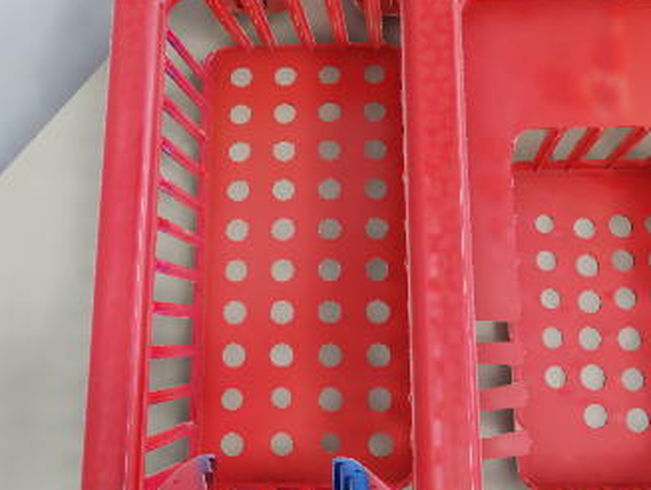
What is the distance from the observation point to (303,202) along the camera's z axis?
29.2 cm

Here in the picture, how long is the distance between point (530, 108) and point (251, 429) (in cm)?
17.1

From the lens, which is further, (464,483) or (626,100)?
(626,100)

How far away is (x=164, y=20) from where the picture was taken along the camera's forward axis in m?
0.246

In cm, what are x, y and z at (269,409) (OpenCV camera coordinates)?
(-2.4, 7.0, 27.7)

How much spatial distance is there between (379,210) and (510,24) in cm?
9.3

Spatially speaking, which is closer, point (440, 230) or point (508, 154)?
point (440, 230)

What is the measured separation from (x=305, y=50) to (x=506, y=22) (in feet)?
0.313

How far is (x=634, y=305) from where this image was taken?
0.280 metres

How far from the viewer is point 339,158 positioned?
29.5cm

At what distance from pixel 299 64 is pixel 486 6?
0.297 ft

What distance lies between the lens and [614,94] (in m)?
0.247

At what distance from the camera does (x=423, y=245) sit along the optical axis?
0.220 metres

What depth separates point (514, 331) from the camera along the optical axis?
0.912 ft

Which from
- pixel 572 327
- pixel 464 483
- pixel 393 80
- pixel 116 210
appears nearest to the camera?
pixel 464 483

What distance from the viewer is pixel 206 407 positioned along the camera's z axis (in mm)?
278

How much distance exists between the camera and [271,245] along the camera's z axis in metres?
0.289

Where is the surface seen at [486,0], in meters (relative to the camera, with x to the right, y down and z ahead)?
(0.063, -0.096, 0.255)

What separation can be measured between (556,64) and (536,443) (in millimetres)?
152

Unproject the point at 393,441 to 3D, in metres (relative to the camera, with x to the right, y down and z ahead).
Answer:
(0.028, 0.082, 0.273)

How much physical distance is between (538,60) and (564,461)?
0.161m

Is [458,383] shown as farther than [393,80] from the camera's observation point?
No

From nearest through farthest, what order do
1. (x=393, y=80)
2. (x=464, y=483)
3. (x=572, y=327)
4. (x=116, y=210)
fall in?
(x=464, y=483) < (x=116, y=210) < (x=572, y=327) < (x=393, y=80)
